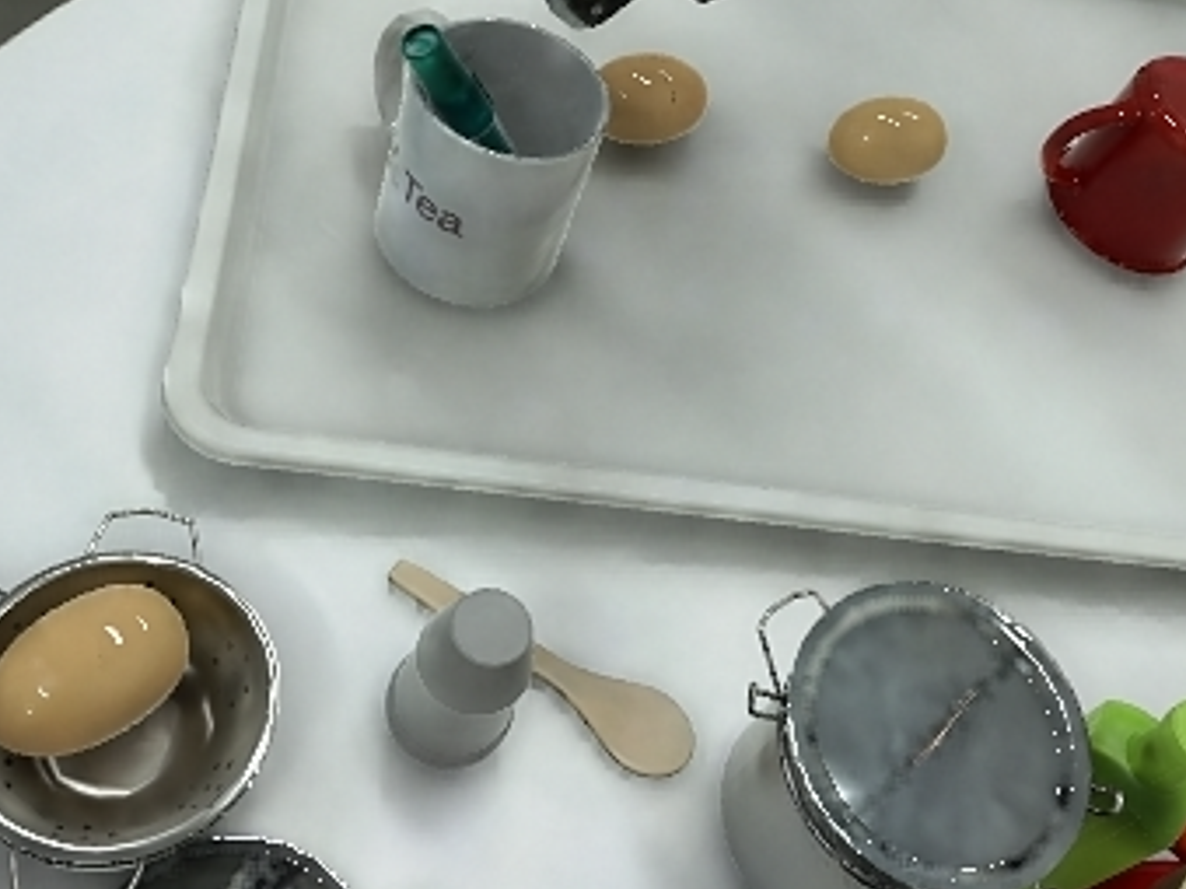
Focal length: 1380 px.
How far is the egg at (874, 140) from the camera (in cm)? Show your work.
Real size: about 6.2 cm
Opposite edges: (825, 140), (948, 140)
Apparent size = 948 - 825 = 123 px
Distance from the camera = focal length * real size / apparent size = 1380 * 6.2 / 123 = 69.6 cm
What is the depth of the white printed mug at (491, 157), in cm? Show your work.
Real size: about 12.3 cm
Opposite edges: (491, 18), (491, 307)
Apparent size = 307 - 18 = 289 px
Distance from the camera = focal length * real size / apparent size = 1380 * 12.3 / 289 = 58.7 cm
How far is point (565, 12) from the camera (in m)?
0.50
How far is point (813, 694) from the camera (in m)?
0.43
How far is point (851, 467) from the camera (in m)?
0.61
